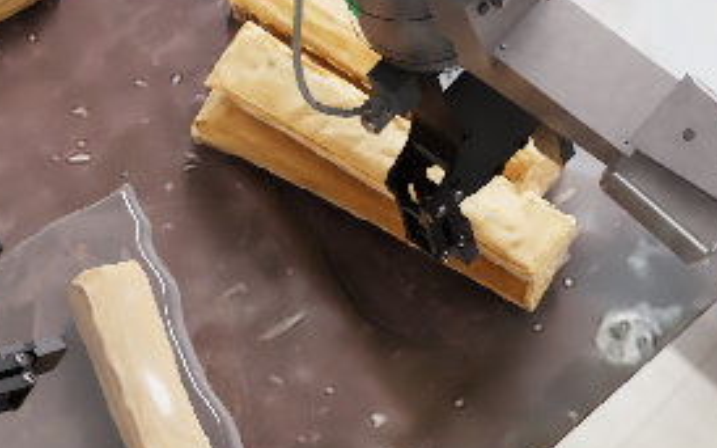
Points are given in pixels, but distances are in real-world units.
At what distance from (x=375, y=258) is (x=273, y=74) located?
9.8cm

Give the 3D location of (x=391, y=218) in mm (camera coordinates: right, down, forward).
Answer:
(15, -2, 925)

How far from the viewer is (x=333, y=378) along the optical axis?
91.8 cm

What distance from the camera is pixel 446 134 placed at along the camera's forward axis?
0.773m

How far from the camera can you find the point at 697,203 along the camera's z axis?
0.664m

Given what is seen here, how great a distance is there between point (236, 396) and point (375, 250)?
0.096 m

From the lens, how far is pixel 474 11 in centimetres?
66.3

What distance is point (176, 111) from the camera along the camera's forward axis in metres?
0.975

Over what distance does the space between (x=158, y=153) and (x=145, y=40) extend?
0.061 metres

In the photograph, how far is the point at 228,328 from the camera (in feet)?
3.057

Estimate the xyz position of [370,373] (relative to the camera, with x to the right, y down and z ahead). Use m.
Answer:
(0.005, 0.069, 0.917)

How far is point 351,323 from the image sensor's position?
3.040ft

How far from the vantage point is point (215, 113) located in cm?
94.9

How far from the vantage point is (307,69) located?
92.8 centimetres

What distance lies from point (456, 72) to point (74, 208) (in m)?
0.289

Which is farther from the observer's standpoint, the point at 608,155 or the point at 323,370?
the point at 323,370

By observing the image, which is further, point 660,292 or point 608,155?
point 660,292

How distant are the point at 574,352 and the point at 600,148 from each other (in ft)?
0.824

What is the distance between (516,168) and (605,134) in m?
0.233

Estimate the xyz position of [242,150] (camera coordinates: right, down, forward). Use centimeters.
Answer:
(-5.5, -3.5, 94.9)
